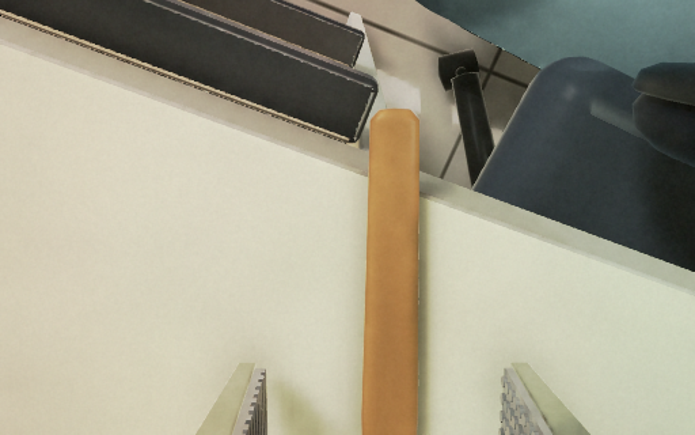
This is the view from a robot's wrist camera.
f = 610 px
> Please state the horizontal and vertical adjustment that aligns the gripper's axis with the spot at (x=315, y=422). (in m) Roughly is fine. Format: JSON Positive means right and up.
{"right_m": -0.02, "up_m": -0.02}
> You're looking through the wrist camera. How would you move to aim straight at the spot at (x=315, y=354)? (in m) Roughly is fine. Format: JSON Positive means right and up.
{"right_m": -0.02, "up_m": 0.01}
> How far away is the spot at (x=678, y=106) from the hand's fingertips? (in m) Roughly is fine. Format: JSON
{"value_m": 0.21}
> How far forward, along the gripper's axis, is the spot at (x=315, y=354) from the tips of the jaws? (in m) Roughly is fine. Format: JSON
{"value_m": 0.01}
